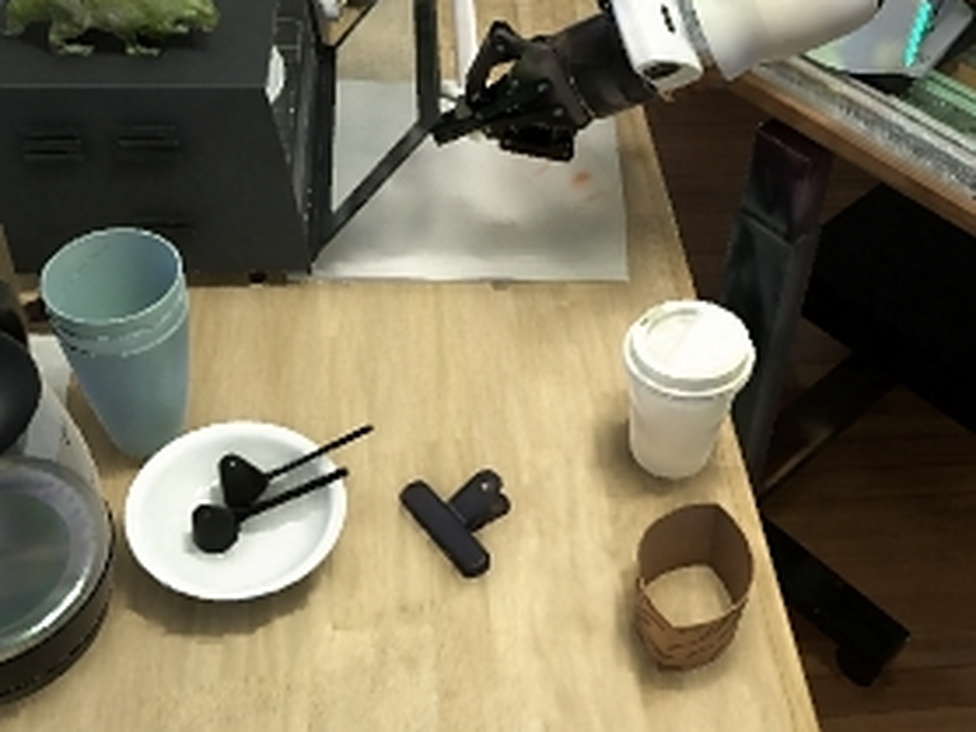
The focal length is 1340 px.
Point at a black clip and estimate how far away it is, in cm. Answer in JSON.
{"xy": [460, 509], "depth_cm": 92.2}
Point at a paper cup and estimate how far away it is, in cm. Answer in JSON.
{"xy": [659, 453], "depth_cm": 95.5}
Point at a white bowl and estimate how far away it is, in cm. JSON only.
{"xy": [278, 530], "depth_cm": 91.1}
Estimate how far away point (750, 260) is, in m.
1.59
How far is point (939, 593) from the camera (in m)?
1.96
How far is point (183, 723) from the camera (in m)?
0.81
